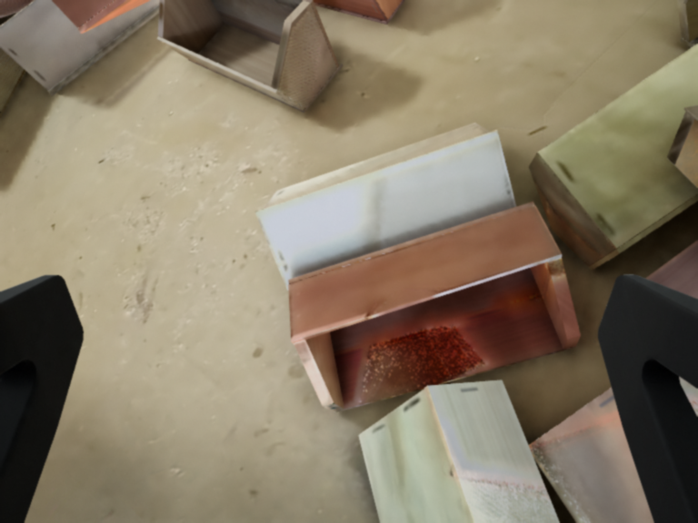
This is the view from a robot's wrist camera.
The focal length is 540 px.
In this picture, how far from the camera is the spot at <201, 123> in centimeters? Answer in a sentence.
It's about 39 centimeters away.
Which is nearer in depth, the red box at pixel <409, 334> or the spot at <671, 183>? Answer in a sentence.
The spot at <671, 183> is nearer the lens.
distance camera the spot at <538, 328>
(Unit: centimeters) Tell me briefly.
Estimated at 26 centimeters.
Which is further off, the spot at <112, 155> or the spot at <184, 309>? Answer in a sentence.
The spot at <112, 155> is further.
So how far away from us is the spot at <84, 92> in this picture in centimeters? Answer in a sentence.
It's roughly 44 centimeters from the lens.
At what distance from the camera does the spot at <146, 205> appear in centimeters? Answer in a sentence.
It's 37 centimeters away.
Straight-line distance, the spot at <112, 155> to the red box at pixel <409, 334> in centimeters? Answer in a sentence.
They're about 27 centimeters apart.
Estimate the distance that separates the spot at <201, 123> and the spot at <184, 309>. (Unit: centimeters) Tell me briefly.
Around 14 centimeters, point to point.
